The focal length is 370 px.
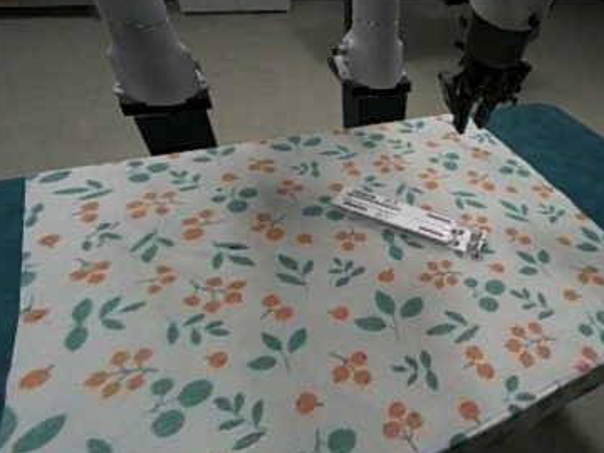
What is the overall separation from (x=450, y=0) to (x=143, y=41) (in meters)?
0.647

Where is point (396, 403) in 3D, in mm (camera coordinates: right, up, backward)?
(117, -217, -413)

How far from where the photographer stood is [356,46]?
1.006 m

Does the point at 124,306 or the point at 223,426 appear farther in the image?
the point at 124,306

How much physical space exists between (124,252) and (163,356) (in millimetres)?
207

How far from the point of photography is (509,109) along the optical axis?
38.07 inches

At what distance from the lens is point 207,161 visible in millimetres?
842

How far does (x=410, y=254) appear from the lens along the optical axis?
0.598m

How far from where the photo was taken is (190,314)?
56.2 centimetres

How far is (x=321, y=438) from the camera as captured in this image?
0.401 meters

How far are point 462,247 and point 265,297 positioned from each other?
0.324 m

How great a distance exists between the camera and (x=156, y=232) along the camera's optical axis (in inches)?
27.42

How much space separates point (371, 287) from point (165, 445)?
1.020 feet

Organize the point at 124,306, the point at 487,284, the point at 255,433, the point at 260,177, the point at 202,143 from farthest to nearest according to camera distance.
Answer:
the point at 202,143
the point at 260,177
the point at 124,306
the point at 487,284
the point at 255,433

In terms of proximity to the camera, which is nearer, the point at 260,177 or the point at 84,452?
the point at 84,452

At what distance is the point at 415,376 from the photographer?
434 mm

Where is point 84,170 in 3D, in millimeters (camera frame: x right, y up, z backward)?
(-341, 80, -841)
